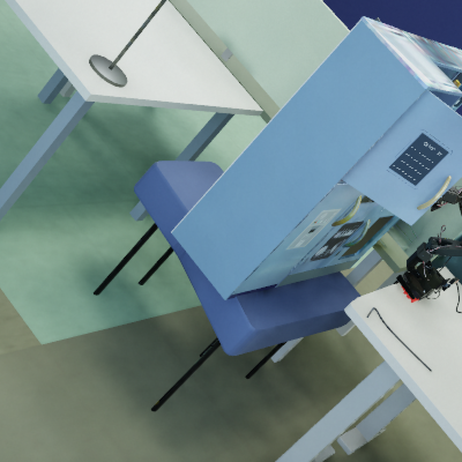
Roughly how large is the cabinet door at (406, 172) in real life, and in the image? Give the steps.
Real size ≈ 30.4 cm
Edges: (377, 203), (460, 116)
Size in pixels = √((460 − 377)² + (203 − 116)²) = 120 px
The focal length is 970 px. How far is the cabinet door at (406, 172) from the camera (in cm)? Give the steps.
Distance = focal length × real size / size in pixels = 970 × 30.4 / 120 = 245.7 cm
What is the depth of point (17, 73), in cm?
366.3
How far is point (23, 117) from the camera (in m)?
3.463
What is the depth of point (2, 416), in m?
2.379
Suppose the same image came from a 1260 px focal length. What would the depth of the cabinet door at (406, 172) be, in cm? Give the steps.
Distance = focal length × real size / size in pixels = 1260 × 30.4 / 120 = 319.2 cm
